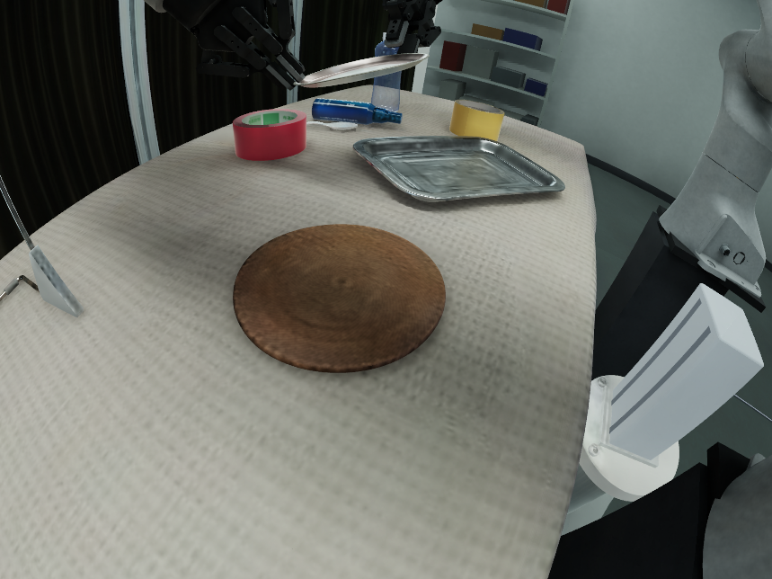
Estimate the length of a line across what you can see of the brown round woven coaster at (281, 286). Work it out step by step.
Real span ~ 15.1 cm
Edges: (232, 298), (445, 298)
Span in pixels = 445 - 232 = 213 px
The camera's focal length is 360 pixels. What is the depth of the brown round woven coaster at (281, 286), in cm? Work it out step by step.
Depth = focal length * real span / span in pixels = 360 * 15.1 / 213 = 25.5 cm
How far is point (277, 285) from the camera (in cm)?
24.5
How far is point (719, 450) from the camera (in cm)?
18.0
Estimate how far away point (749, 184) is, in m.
0.294
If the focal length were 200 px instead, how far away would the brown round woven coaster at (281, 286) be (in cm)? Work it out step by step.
Depth = focal length * real span / span in pixels = 200 * 15.1 / 213 = 14.2 cm
